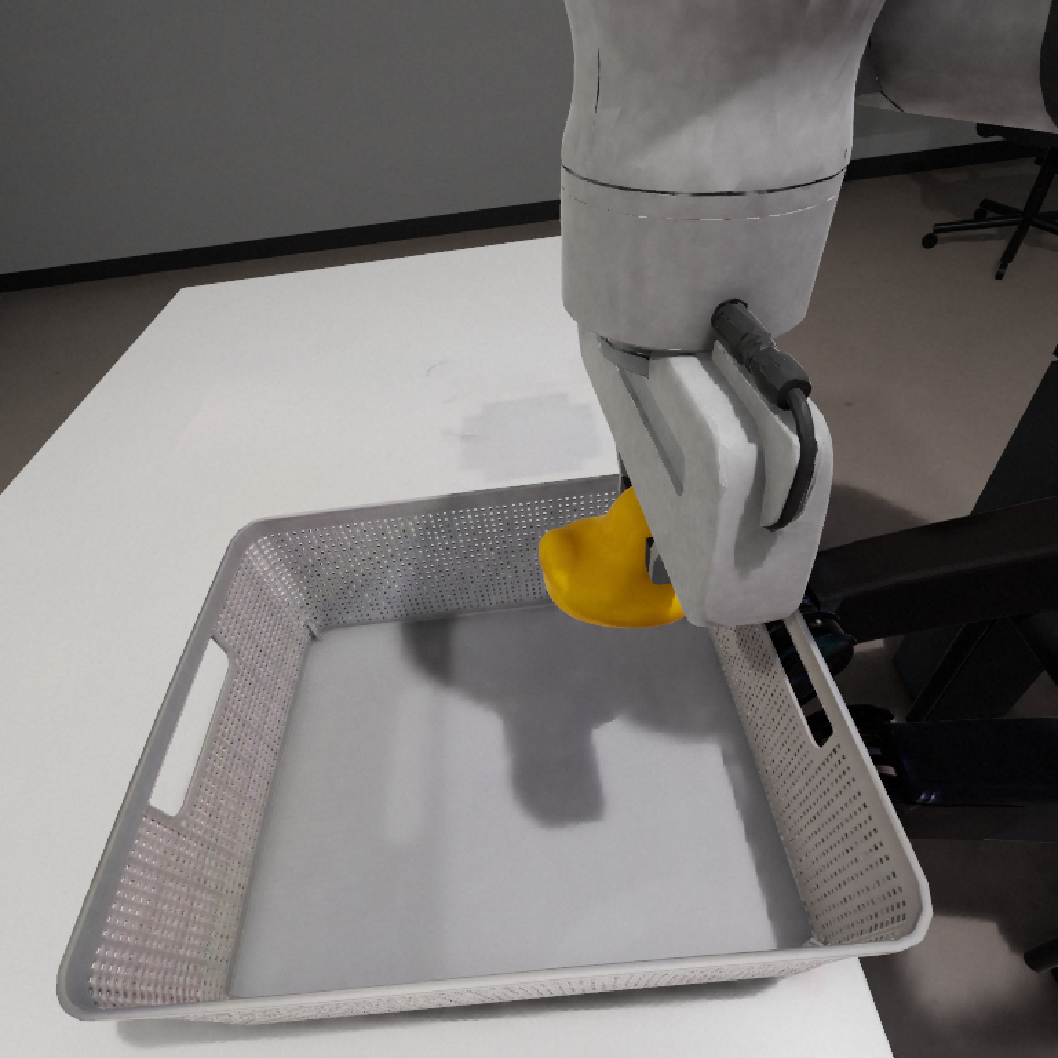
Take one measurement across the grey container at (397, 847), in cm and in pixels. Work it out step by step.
Actual size ≈ 28.8 cm
Edges: (452, 493), (499, 1001)
Size in the image = √((499 − 452)² + (1001 − 493)²) = 510 px
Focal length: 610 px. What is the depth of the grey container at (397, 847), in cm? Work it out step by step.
Distance = focal length × actual size / size in the image = 610 × 28.8 / 510 = 34.4 cm
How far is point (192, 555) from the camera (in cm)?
59.6
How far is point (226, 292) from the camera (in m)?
1.08
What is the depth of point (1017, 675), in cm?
103.5
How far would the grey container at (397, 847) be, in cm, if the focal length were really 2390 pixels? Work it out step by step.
Distance = focal length × actual size / size in the image = 2390 × 28.8 / 510 = 135.0 cm
